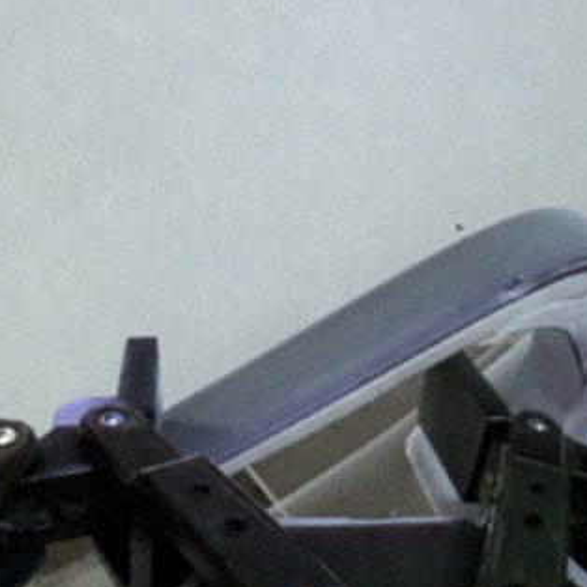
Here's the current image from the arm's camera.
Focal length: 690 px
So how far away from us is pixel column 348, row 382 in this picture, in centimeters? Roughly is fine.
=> about 14 centimeters
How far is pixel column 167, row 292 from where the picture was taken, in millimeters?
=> about 274 millimeters
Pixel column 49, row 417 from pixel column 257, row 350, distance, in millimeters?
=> about 95 millimeters
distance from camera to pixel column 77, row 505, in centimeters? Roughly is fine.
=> about 11 centimeters
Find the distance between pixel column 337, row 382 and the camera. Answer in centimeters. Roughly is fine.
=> about 14 centimeters
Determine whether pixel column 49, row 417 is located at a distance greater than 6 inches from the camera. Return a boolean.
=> true
